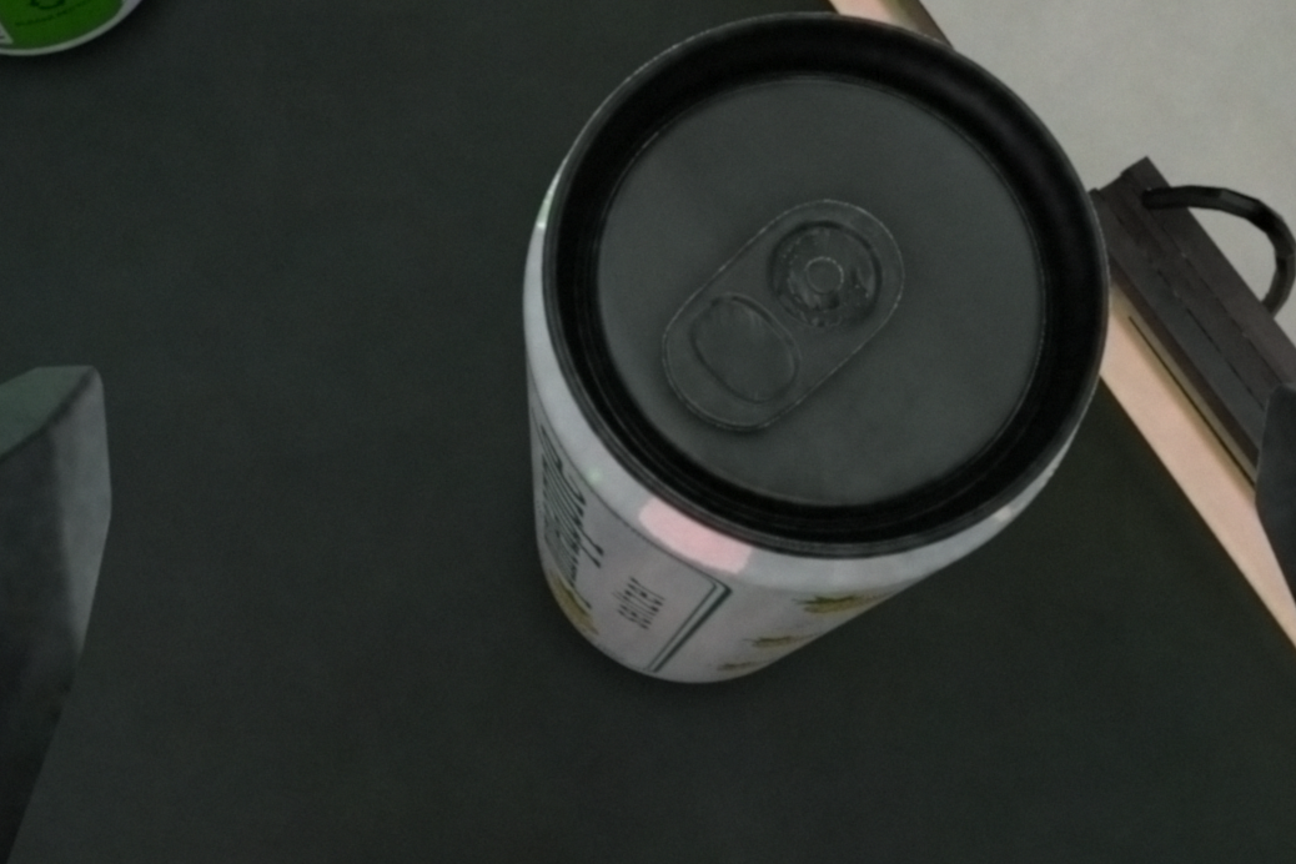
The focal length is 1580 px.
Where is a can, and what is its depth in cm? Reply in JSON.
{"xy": [860, 410], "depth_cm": 14.8}
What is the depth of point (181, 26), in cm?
32.5
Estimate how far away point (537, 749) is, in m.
0.281
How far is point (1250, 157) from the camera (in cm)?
125.2
